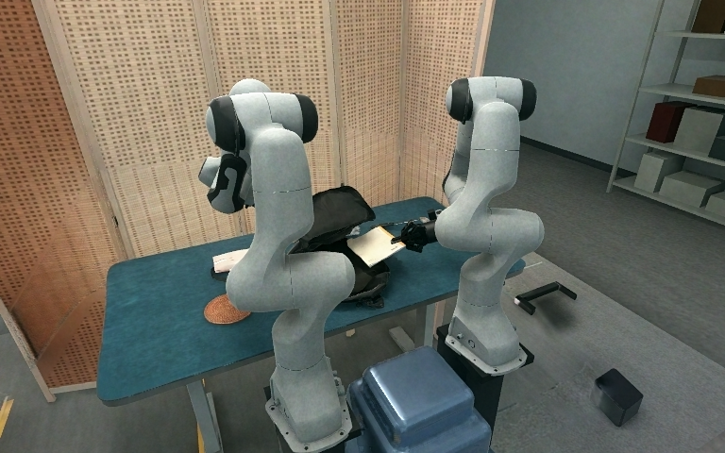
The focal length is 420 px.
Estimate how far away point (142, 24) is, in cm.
147.6
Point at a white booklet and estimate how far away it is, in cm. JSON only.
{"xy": [370, 249], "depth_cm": 147.3}
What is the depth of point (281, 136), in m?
0.742
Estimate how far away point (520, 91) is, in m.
0.997
